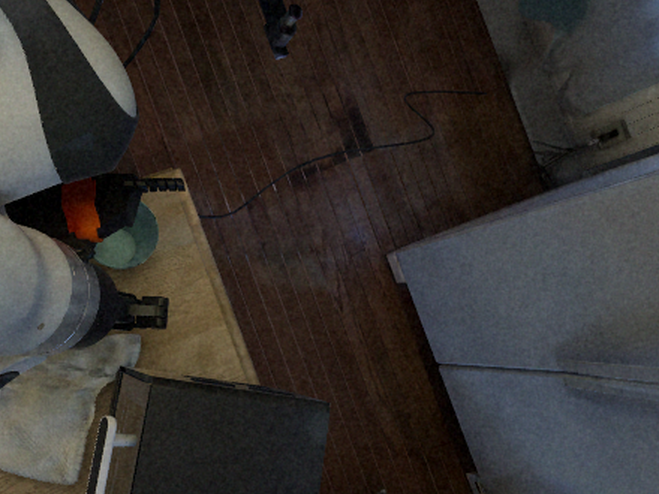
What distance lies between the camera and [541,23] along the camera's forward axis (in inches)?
82.74

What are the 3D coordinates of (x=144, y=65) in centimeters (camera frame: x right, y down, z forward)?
(-58.0, -56.7, 172.5)

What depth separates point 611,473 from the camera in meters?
1.368

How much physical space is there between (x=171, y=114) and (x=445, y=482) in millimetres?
1518

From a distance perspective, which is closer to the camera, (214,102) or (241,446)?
(241,446)

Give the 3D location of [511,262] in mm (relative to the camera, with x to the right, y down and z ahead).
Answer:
(437, 41, 1429)

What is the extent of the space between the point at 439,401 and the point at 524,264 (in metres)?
0.762

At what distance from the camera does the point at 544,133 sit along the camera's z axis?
7.267ft

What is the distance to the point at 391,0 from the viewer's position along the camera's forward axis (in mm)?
2127

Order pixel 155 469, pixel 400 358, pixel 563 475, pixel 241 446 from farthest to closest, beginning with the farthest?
pixel 400 358 → pixel 563 475 → pixel 241 446 → pixel 155 469

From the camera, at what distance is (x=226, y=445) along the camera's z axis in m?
0.578

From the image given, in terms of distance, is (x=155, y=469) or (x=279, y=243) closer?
(x=155, y=469)

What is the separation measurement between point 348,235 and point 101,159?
1.618 metres

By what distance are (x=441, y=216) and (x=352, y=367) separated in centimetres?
63.8

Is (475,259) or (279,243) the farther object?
(279,243)

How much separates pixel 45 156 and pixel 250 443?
397 millimetres

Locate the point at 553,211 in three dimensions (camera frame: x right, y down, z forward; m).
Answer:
(0.474, -0.073, 1.273)

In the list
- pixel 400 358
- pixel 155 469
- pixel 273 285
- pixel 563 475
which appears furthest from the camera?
pixel 400 358

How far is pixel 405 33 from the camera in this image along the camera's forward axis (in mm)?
2130

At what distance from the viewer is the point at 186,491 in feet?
1.820

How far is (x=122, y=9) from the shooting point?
5.651ft

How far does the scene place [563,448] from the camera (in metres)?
1.479

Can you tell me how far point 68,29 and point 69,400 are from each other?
53.5 cm
